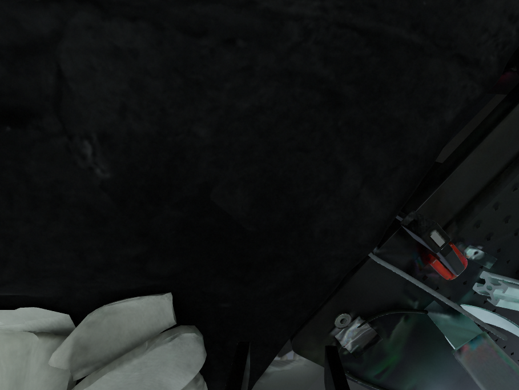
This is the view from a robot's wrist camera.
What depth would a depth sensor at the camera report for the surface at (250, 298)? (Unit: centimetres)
approx. 18.2 cm
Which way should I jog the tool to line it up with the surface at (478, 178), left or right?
right
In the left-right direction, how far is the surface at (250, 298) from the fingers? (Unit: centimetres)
left 2.9 cm
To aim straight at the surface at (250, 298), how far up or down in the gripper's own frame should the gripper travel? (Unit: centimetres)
up 0.7 cm
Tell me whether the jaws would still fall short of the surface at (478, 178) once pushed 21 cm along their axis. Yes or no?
no
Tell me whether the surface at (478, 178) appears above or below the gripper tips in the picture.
above
